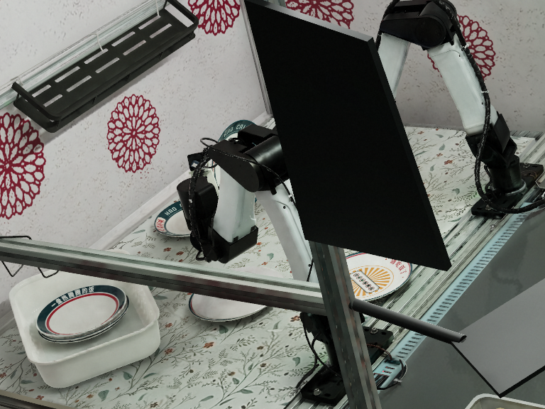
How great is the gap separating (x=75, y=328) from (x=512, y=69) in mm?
1096

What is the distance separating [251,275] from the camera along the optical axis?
1.860m

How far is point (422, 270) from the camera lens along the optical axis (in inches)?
99.21

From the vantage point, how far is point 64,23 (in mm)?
2789

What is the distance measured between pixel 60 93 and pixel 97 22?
8.88 inches

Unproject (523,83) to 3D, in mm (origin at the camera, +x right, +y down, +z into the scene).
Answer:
(541, -261, 2941)

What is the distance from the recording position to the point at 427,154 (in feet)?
9.635

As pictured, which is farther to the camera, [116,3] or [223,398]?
[116,3]

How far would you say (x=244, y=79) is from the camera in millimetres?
3285

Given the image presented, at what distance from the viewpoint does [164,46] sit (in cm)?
284.4

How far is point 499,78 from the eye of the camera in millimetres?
2969

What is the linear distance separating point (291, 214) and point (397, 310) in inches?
13.63

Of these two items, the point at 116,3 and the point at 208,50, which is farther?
the point at 208,50

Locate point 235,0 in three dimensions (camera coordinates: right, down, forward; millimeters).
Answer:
(-88, -483, 3229)

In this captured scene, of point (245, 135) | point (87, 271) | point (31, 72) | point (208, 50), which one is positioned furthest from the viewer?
point (208, 50)

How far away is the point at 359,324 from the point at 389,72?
3.186 feet

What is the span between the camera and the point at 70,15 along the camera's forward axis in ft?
9.185
